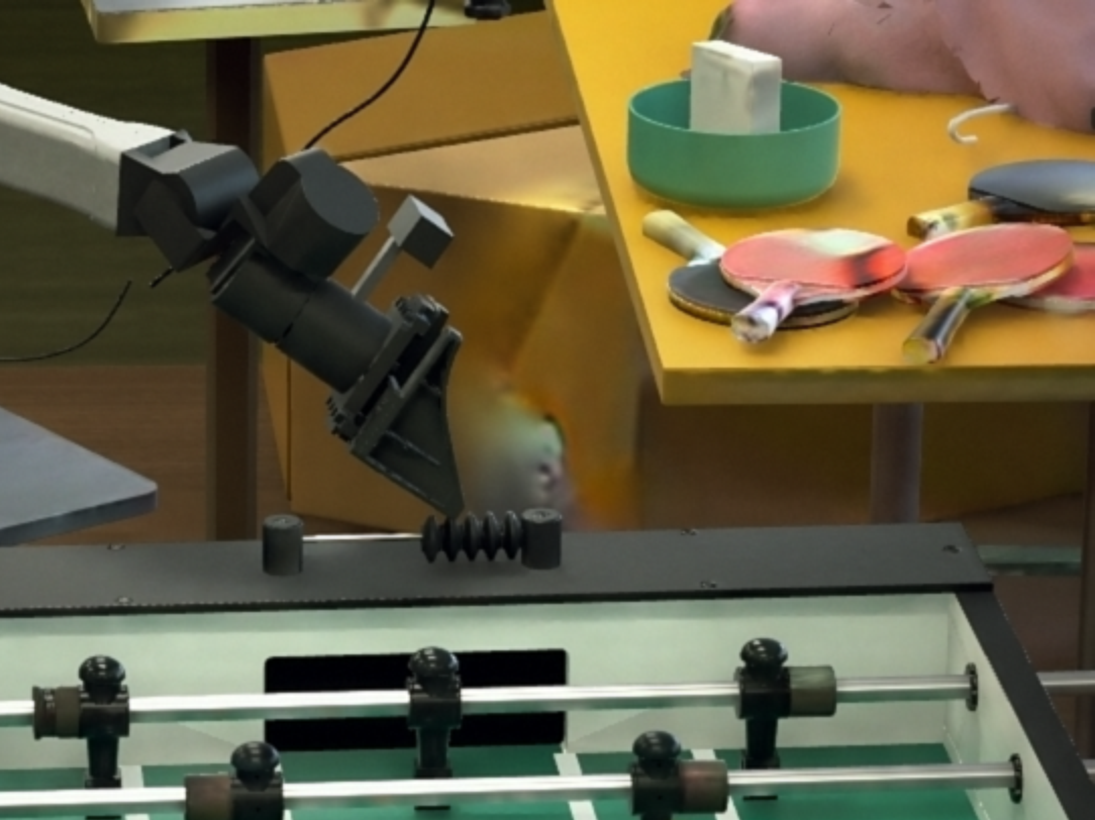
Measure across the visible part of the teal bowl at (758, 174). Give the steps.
True size ≈ 17.3 cm
Opposite edges: (626, 142), (840, 147)
Apparent size = √((840 - 626)² + (147 - 142)²) = 214 px
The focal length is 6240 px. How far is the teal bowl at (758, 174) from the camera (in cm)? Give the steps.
Depth = focal length × true size / apparent size = 6240 × 17.3 / 214 = 504.4 cm
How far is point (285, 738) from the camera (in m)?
4.075
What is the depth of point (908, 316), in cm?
478.6
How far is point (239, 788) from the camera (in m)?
3.724
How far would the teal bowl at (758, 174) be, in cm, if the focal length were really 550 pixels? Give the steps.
Depth = focal length × true size / apparent size = 550 × 17.3 / 214 = 44.5 cm
